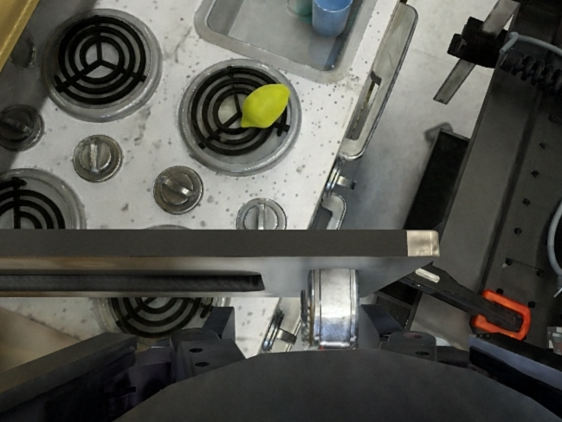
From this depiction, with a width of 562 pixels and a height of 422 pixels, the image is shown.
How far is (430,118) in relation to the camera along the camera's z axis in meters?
1.224

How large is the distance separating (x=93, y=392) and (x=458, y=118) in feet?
3.952

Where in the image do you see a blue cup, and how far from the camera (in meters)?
[332,9], 0.728 meters

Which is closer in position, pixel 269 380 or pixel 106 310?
pixel 269 380

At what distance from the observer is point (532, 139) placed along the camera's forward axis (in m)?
0.462

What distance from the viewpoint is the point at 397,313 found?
1072 mm

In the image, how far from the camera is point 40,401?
0.346 feet

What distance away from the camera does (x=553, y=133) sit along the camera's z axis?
0.463 metres

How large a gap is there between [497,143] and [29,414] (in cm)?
44.5

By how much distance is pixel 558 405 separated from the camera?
110mm

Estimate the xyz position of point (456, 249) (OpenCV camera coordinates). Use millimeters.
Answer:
(139, 30, 454)

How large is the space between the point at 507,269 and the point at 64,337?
40.7cm

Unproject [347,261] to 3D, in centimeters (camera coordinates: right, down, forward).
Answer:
(2.2, 1.7, 19.3)

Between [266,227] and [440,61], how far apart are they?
0.834 m

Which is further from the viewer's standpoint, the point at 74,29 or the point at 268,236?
the point at 74,29

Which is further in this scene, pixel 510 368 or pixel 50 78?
pixel 50 78

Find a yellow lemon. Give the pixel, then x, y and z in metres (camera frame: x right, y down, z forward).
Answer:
(259, 108), at (-0.022, -0.103, 0.576)

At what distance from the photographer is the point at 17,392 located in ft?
0.339

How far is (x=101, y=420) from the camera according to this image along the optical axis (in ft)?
0.402
